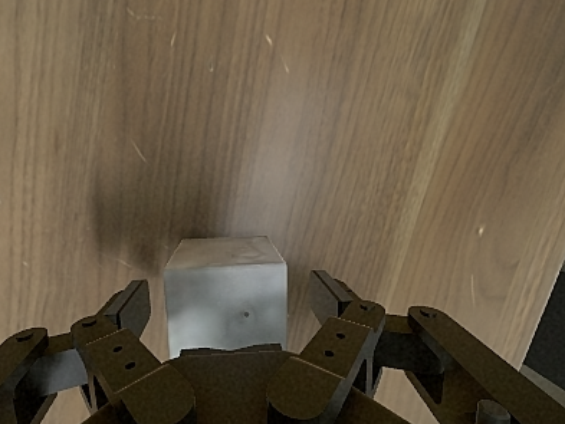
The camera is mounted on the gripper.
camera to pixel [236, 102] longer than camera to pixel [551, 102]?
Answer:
No
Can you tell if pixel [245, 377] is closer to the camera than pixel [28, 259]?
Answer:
Yes
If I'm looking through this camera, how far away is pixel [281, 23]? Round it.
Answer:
6 inches
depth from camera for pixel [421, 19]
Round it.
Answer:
7 inches
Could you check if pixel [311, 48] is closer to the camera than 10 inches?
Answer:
Yes
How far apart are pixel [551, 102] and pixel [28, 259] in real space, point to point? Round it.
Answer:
13 inches
